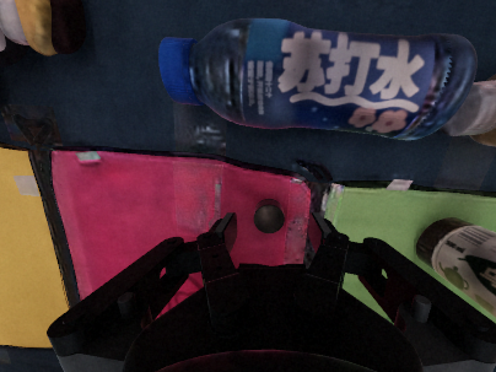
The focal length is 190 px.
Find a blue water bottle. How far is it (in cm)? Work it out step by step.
Position in the image: (406, 91)
Edges: (189, 66), (470, 89)
Size in pixels = √((470 − 189)² + (89 − 66)²) = 282 px
True size ≈ 18.0 cm
Distance = focal length × true size / size in pixels = 190 × 18.0 / 282 = 12.1 cm
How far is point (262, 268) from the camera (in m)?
0.084
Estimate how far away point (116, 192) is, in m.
0.203
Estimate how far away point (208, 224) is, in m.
0.214
